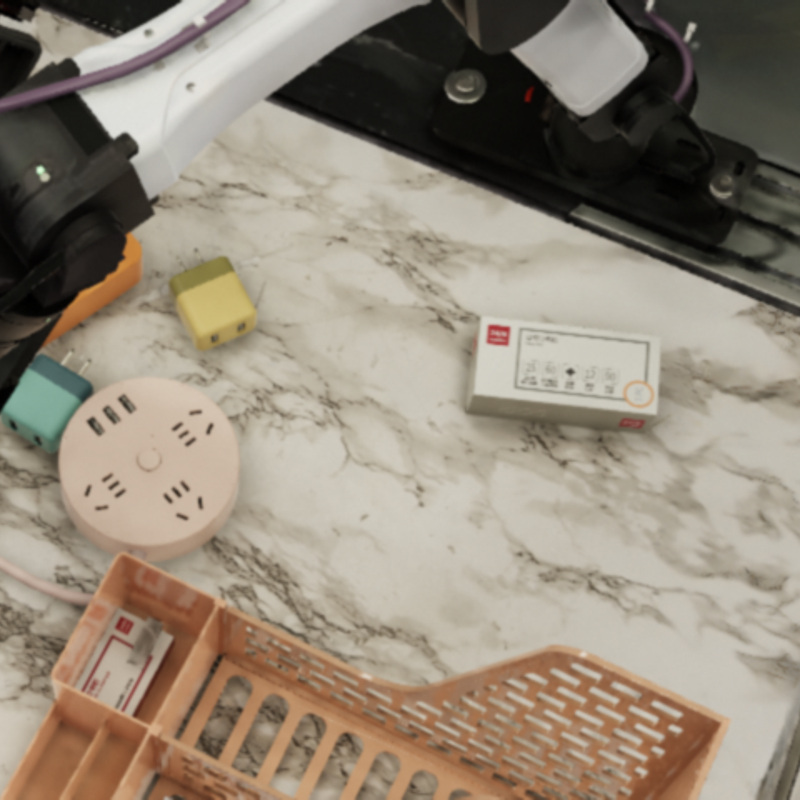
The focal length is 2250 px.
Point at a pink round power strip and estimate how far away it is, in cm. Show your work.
Location: (147, 459)
Opposite edges: (58, 469), (240, 469)
Span in the image = 240 − 58 = 182 px
Physical span ≈ 10.8 cm
Distance = focal length × physical span ÷ span in the image = 2250 × 10.8 ÷ 182 = 133.5 cm
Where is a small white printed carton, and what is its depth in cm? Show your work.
Location: (527, 374)
Opposite edges: (470, 364), (658, 385)
Span in the image = √((658 − 470)² + (385 − 364)²) = 189 px
Physical span ≈ 11.5 cm
Distance = focal length × physical span ÷ span in the image = 2250 × 11.5 ÷ 189 = 136.9 cm
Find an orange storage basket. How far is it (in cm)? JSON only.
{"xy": [84, 737], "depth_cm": 130.5}
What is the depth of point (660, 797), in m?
1.166
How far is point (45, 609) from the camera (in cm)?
133.9
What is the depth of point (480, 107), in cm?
145.2
